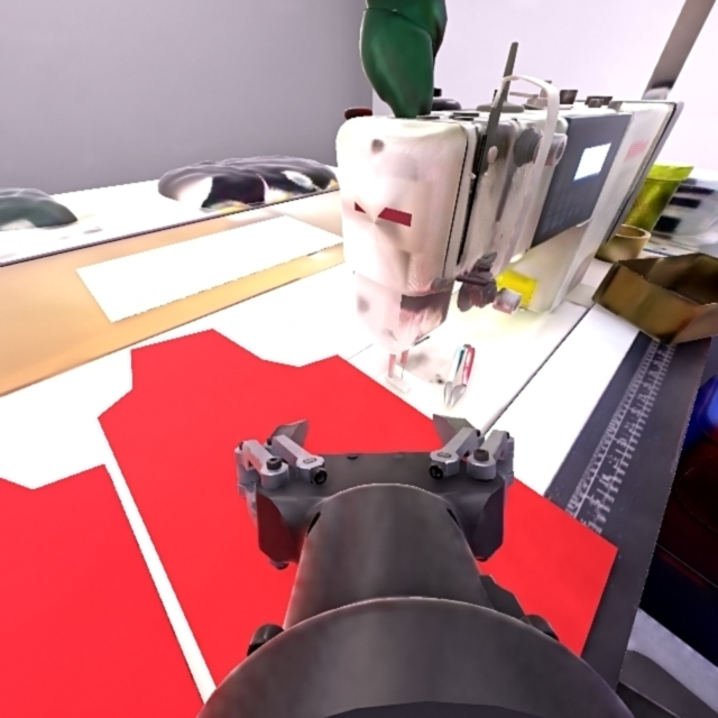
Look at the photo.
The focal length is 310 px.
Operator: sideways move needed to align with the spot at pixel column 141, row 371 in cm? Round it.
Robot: Roughly 25 cm to the left for the spot at pixel column 141, row 371.
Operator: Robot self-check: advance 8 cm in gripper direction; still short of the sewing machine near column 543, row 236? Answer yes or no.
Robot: no
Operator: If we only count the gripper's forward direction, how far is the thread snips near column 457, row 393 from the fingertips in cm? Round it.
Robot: The thread snips near column 457, row 393 are 8 cm ahead.
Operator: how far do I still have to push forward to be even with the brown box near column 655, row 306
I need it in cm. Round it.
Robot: The brown box near column 655, row 306 is 16 cm ahead.
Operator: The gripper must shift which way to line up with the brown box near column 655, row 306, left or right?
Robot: Looks like right.
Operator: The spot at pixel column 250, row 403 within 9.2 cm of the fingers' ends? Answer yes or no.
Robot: no
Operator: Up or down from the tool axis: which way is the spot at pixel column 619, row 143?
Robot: To aim directly at the spot at pixel column 619, row 143, the end effector must shift, in its own frame, up.
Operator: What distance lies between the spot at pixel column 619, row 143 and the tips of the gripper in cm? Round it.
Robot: It's 33 cm.
